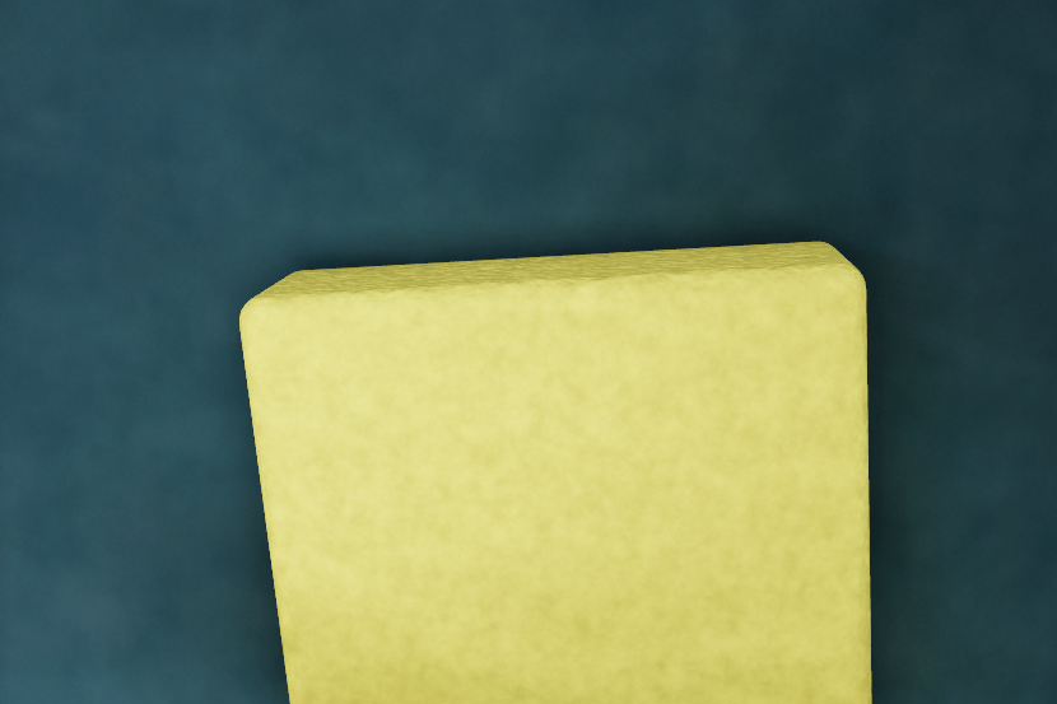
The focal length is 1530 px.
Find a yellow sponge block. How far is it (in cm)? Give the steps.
Location: (684, 582)
Endpoints: (285, 663), (871, 631)
Span in pixels = sqrt((871 - 285)^2 + (663 - 631)^2) = 587 px
Actual span: about 6.9 cm
Distance = focal length * actual span / span in pixels = 1530 * 6.9 / 587 = 18.0 cm
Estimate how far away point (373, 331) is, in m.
0.169
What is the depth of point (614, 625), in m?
0.179
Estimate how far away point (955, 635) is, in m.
0.209
